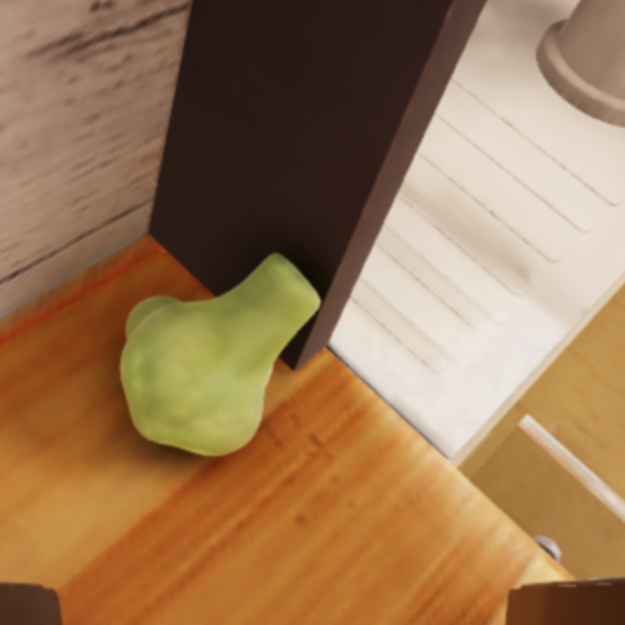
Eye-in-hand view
which is nearer, the point at (228, 51) or the point at (168, 232)
a: the point at (228, 51)
b: the point at (168, 232)
Answer: a
Is it the point at (580, 87) or the green toy vegetable seen at (191, 387) that's closer to the camera?
a: the green toy vegetable seen at (191, 387)
b: the point at (580, 87)
Answer: a
Less than 9 cm from the camera: is that where the point at (252, 198) is?
a: No
b: Yes
Answer: a
What distance is the point at (620, 473) from the camera at?
a: 65.2 cm
b: 32.2 cm
Answer: b
Camera distance of the point at (545, 69)?
a: 18.1 cm
b: 43.3 cm
c: 28.0 cm
Answer: c
Depth to the point at (158, 317), please.
a: 15.9 cm
b: 9.3 cm
Answer: a
Distance from the point at (168, 232) to the green toy vegetable seen at (191, 387)?
a: 11.0 cm
b: 5.2 cm
c: 2.5 cm
d: 23.0 cm
Answer: b
Give me the direct distance from the point at (228, 51) to the point at (545, 69).
a: 31.5 cm
b: 16.1 cm
c: 4.2 cm
d: 8.2 cm
Answer: b
